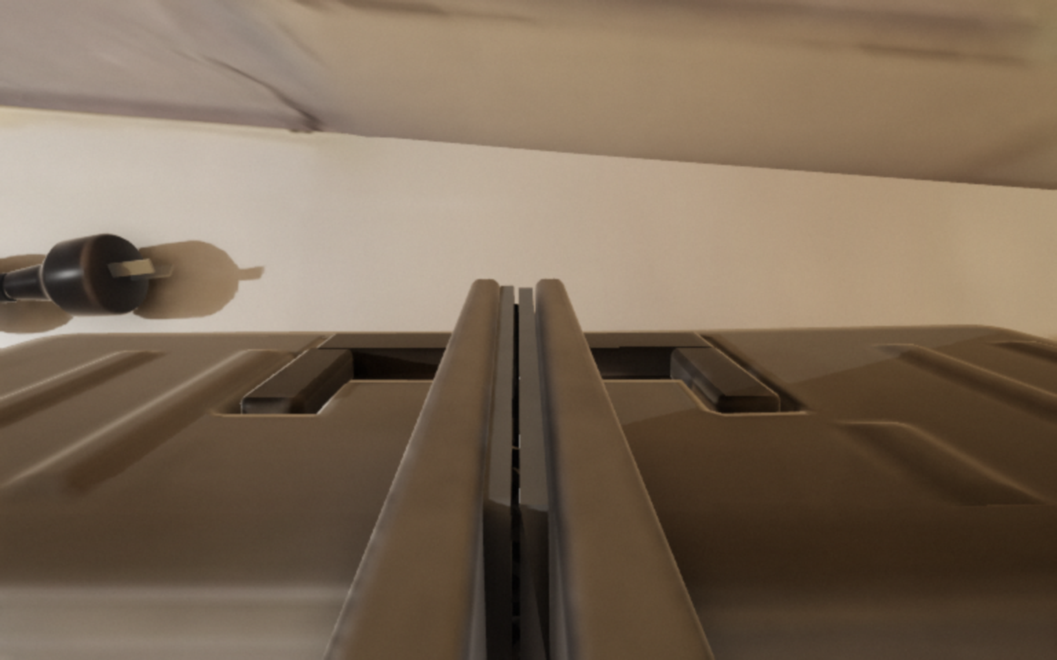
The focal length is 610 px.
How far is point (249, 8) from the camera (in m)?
0.22
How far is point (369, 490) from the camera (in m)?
0.09
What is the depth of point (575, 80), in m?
0.26
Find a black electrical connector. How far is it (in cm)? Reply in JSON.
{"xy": [110, 266], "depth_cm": 27.8}
